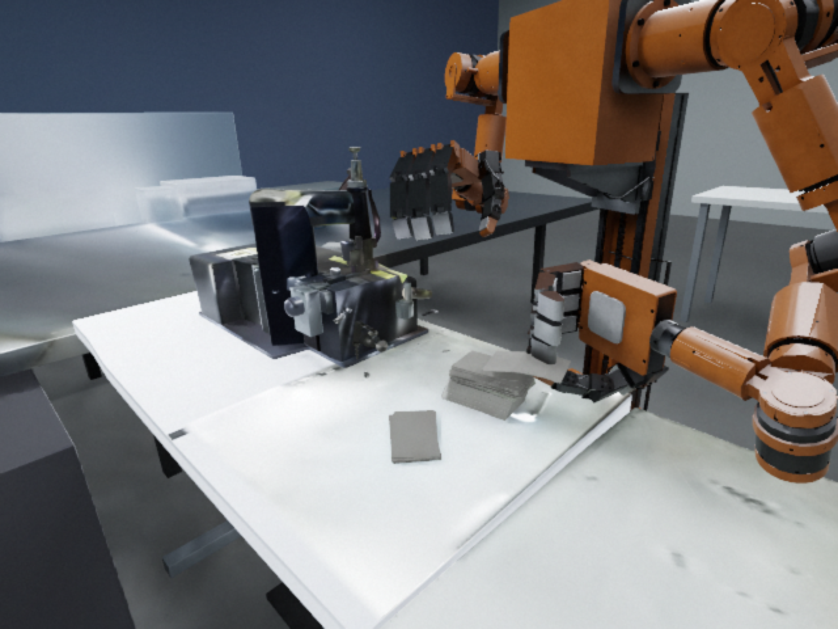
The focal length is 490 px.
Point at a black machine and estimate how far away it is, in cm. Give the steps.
Location: (288, 274)
Opposite edges: (266, 188), (343, 368)
Size in pixels = √((343 − 266)² + (368 − 188)²) = 196 px
Actual size ≈ 34.2 cm
Distance = focal length × actual size ÷ size in pixels = 490 × 34.2 ÷ 196 = 85.5 cm
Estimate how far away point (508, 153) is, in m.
1.16
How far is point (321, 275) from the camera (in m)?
0.92
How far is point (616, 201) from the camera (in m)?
1.17
